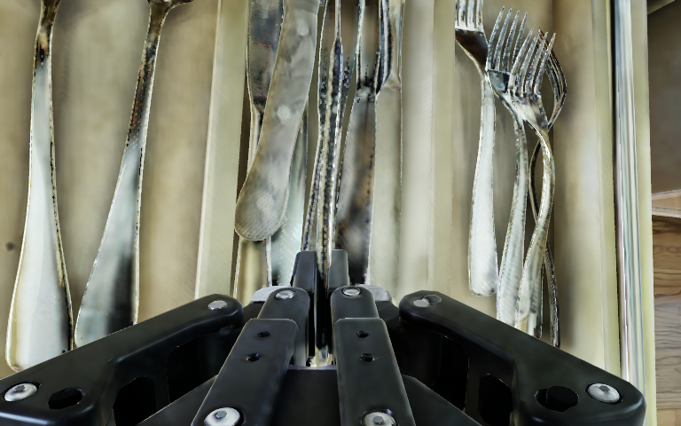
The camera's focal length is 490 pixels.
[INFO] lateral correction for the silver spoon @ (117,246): Left
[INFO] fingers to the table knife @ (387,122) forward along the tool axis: 2.6 inches
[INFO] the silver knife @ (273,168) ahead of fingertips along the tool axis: 1.1 inches
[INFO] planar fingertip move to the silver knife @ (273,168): Left: 0.8 inches / up: 1.4 inches
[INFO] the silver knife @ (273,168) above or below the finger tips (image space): Above
